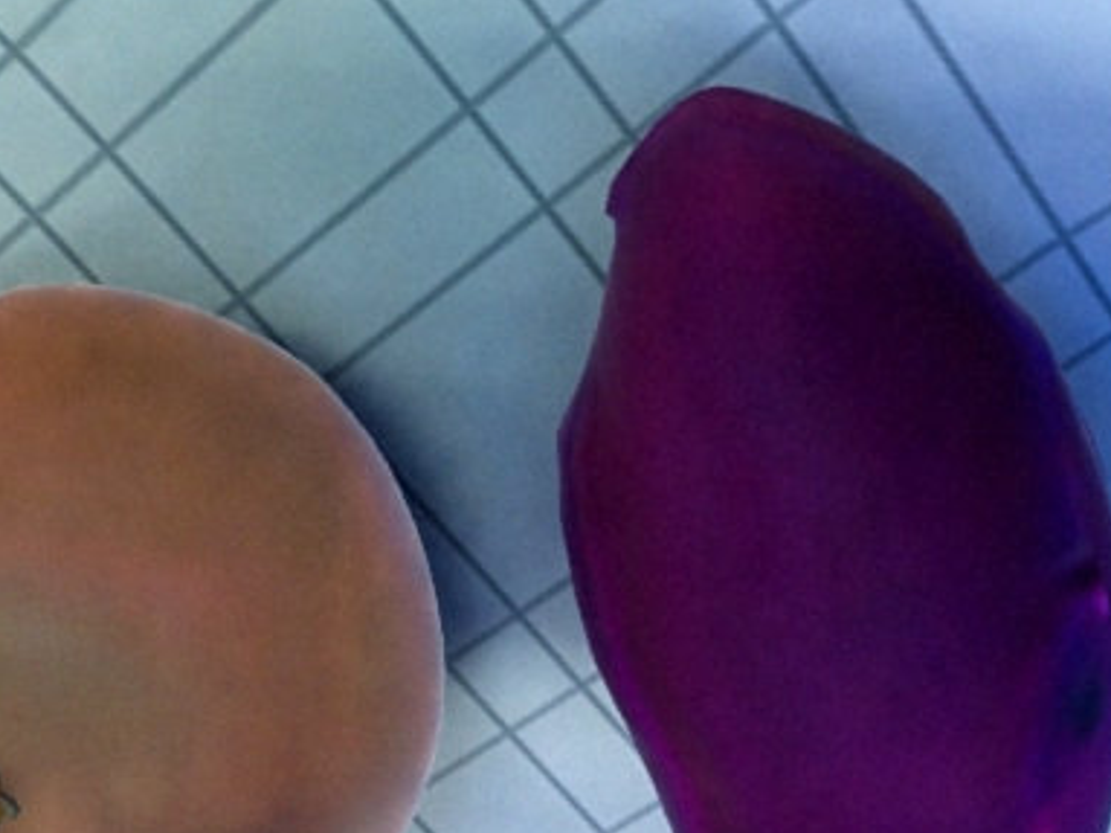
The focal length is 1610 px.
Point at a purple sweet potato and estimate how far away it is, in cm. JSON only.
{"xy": [929, 663], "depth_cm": 14.6}
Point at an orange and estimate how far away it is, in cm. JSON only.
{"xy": [216, 654], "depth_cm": 14.7}
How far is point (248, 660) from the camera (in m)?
0.149
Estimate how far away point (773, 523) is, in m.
0.143
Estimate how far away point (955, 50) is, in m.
0.163
